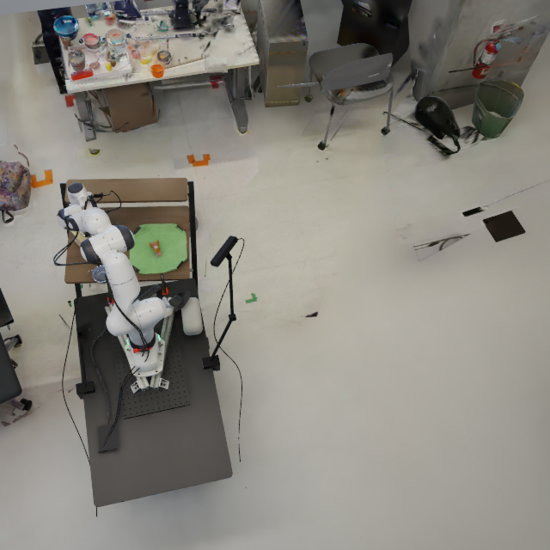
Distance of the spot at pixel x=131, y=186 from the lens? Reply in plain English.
Somewhere near 3.37 meters.
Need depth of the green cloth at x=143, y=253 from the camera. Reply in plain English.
That's 3.33 meters.
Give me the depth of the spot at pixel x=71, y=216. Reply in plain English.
It's roughly 2.81 meters from the lens.
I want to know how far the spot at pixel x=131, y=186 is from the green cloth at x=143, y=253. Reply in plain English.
~0.37 meters
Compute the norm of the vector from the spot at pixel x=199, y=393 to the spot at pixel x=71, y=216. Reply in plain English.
Estimated: 0.99 meters.
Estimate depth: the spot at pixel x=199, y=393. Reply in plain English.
Somewhere near 2.98 meters.
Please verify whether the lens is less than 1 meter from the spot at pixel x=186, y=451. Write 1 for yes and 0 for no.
0
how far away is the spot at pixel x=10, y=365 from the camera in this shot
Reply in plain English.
It's 3.28 meters away.
